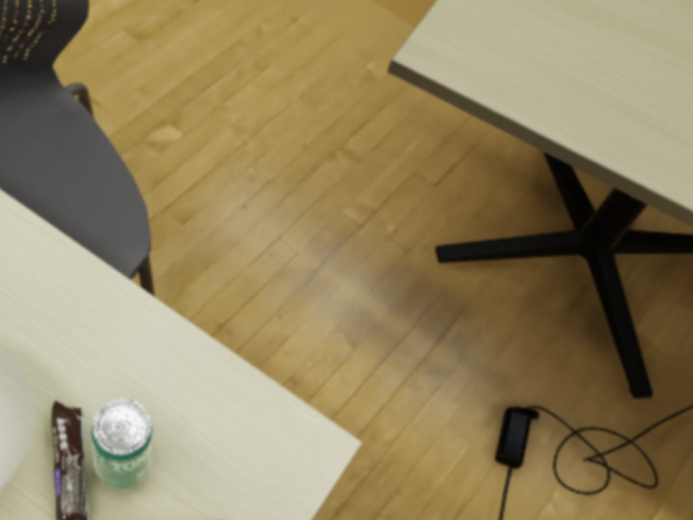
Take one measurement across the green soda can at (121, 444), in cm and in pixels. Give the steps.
Actual span ~ 5.5 cm
Edge pixels: (91, 444), (150, 444)
Span in the image = 150 - 91 = 59 px
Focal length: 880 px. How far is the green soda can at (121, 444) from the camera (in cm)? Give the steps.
Distance from the camera = focal length * actual span / span in the image = 880 * 5.5 / 59 = 82.0 cm
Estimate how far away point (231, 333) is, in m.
1.813
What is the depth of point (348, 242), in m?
1.977
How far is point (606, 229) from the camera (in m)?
1.900
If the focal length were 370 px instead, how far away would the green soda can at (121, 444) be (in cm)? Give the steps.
Distance from the camera = focal length * actual span / span in the image = 370 * 5.5 / 59 = 34.5 cm
